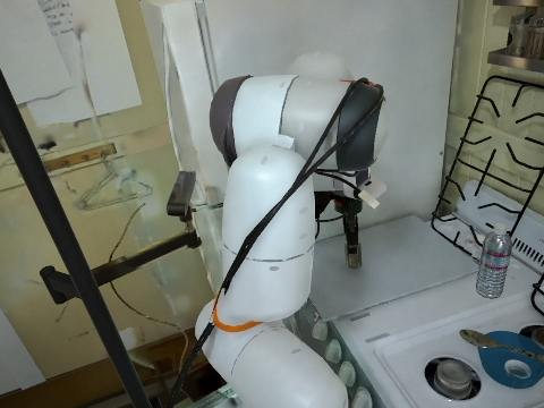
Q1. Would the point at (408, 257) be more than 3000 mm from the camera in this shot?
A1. No

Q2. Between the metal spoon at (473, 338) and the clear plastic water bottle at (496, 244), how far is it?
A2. Roughly 208 mm

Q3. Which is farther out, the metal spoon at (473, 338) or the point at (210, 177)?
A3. The point at (210, 177)

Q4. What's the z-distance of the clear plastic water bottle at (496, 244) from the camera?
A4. Roughly 931 mm

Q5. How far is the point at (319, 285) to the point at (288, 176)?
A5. Roughly 735 mm

